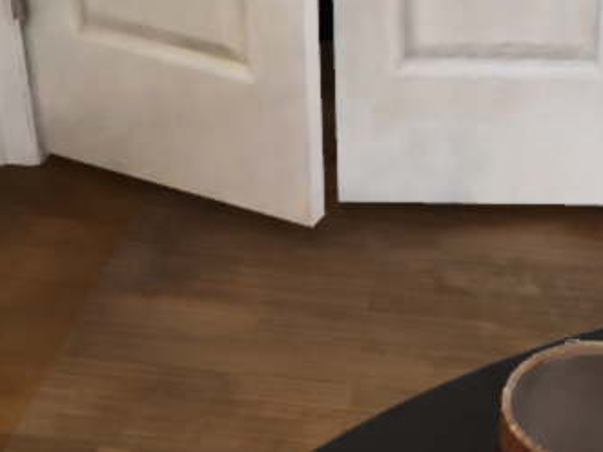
In this image, the depth of the spot at pixel x=177, y=343 is roughly 7 ft.
In the comparison between the copper mug @ x=589, y=432 and the spot at pixel x=279, y=288, the closer to the camera is the copper mug @ x=589, y=432.
The 3D distance between the spot at pixel x=480, y=123 and the copper mug @ x=589, y=432 comes to 5 ft.
The camera sees the spot at pixel x=480, y=123 at a depth of 7 ft.
Relative to the camera, the spot at pixel x=135, y=449 sits at a depth of 6 ft.
